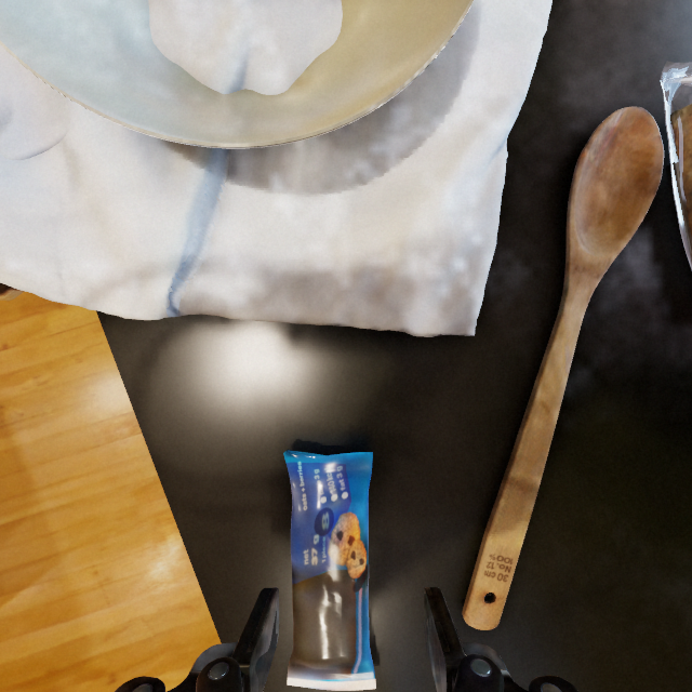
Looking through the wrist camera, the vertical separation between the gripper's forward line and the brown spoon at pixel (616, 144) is 223 mm up.
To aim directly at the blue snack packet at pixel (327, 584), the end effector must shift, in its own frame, down.
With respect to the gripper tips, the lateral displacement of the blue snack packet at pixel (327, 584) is 14 mm left.
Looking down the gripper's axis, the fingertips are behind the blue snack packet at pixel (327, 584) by 35 mm.
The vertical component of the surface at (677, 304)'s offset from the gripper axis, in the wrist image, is 140 mm up.
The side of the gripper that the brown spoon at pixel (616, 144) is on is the right.
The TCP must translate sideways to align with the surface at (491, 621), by 81 mm right.
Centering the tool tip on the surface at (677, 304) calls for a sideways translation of 192 mm right.
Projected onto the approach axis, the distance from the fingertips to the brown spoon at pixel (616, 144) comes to 17 mm.
